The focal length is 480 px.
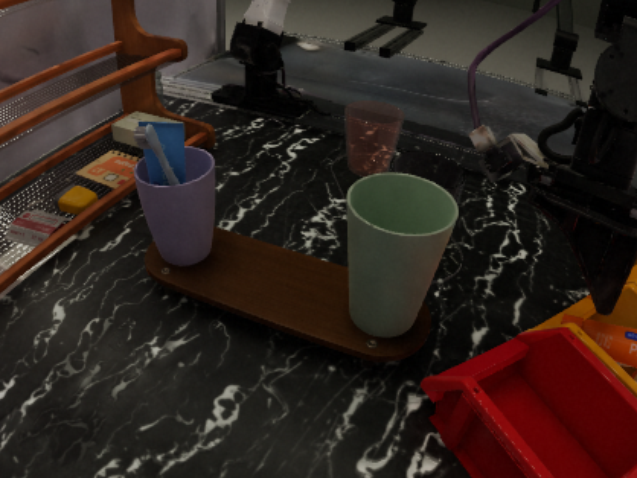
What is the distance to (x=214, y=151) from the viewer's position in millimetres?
736

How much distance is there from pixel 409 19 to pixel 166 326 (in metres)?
1.313

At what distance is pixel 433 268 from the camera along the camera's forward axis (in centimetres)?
36.9

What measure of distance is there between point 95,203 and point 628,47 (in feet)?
1.914

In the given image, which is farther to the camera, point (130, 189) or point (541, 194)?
point (130, 189)

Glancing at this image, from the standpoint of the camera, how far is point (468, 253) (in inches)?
22.24

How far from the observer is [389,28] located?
4.824 ft

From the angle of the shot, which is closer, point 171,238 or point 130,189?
point 171,238

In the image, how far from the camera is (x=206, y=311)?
47.3 cm

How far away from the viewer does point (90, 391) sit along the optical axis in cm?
38.4

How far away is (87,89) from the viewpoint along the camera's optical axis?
524mm

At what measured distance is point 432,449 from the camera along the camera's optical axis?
360 mm

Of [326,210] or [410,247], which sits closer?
[410,247]

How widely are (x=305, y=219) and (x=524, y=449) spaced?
39.6 cm

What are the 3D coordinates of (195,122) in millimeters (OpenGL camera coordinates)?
(-195, 183, -725)

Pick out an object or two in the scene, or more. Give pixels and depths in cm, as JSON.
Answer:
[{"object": "brown wooden tray", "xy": [243, 265], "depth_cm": 48.7}, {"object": "red bin", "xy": [575, 451], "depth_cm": 34.9}, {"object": "green cup", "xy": [392, 267], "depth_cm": 35.3}]

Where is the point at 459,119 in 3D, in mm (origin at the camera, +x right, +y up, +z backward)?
(276, 235, -893)

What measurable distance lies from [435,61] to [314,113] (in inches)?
21.03
